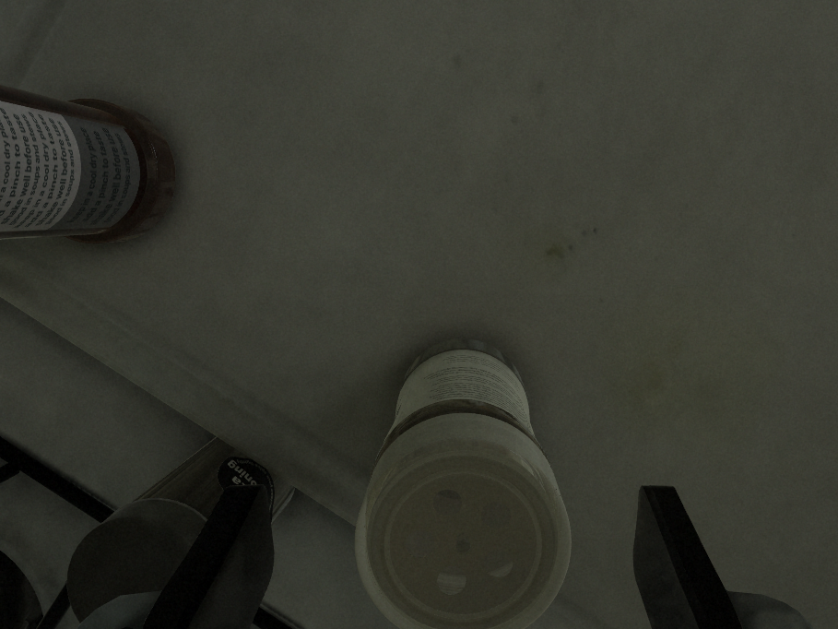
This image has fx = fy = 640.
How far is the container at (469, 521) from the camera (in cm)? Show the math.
Real size: about 4.2 cm
Edges: (357, 521), (568, 521)
Size in pixels = 568 - 357 = 211 px
Depth = focal length * real size / size in pixels = 640 * 4.2 / 211 = 12.7 cm
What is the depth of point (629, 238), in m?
0.228
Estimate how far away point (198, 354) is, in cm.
23.8
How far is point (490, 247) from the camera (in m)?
0.230
